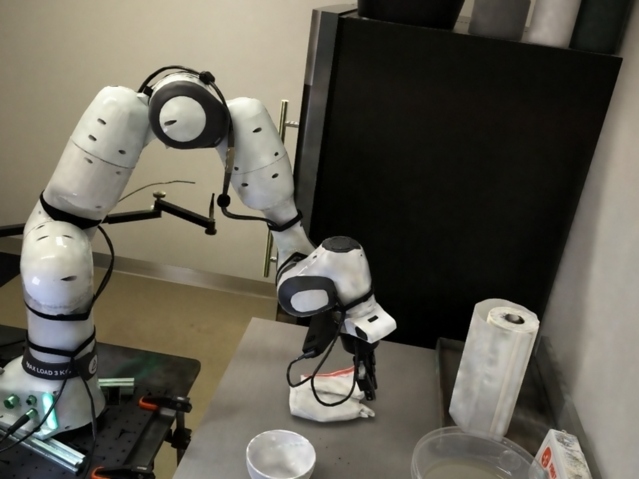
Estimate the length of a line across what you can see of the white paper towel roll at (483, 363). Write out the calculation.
True span ~ 13.6 cm
Edge pixels: (461, 357), (524, 374)
Span in pixels = sqrt((524 - 461)**2 + (374 - 357)**2) = 65 px
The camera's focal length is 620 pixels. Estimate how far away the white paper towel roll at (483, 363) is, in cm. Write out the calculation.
Depth = focal length * true span / span in pixels = 620 * 13.6 / 65 = 129.7 cm
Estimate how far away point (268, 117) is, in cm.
102.7
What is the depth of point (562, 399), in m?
1.400
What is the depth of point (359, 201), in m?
1.654
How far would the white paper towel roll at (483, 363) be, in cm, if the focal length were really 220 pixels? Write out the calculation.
Depth = focal length * true span / span in pixels = 220 * 13.6 / 65 = 46.0 cm
